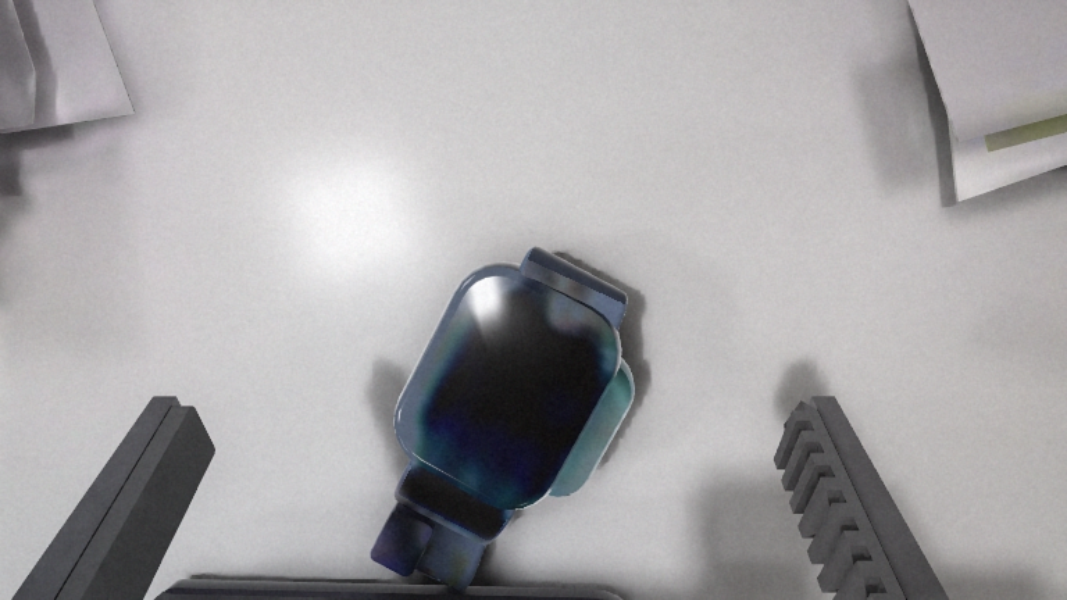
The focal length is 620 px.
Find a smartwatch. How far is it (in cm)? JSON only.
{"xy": [555, 389], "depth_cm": 12.7}
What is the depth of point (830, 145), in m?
0.148
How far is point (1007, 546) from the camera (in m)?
0.155
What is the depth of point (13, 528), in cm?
16.0
